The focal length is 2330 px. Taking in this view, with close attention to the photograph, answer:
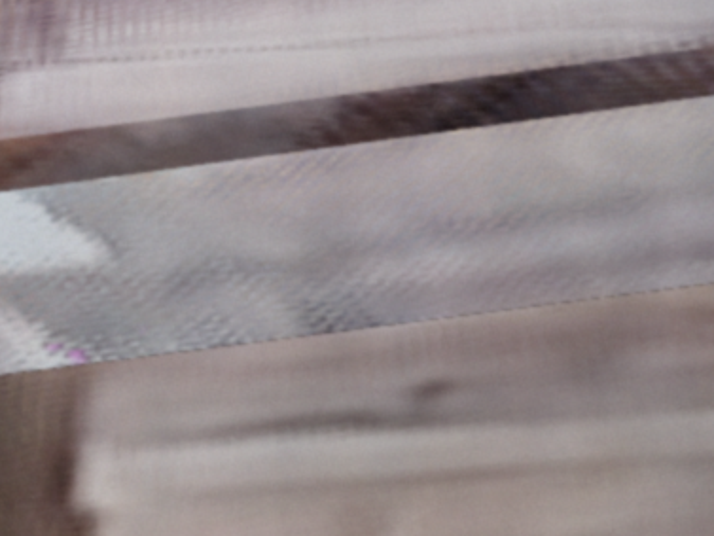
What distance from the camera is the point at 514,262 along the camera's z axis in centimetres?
43.8

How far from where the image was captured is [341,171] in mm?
457

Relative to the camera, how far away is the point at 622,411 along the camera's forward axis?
414mm

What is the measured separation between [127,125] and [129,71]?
0.047 ft

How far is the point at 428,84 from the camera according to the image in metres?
0.47

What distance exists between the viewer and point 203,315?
17.31 inches

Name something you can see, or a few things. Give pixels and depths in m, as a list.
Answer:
- wooden slat [139, 239]: 0.453 m

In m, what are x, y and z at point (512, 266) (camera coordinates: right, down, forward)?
(0.029, 0.000, 0.437)

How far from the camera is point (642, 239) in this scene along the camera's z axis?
43.7 centimetres

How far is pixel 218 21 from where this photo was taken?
491 millimetres

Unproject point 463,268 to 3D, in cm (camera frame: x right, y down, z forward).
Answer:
(2.0, 0.0, 43.8)

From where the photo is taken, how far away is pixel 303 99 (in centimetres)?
47.5
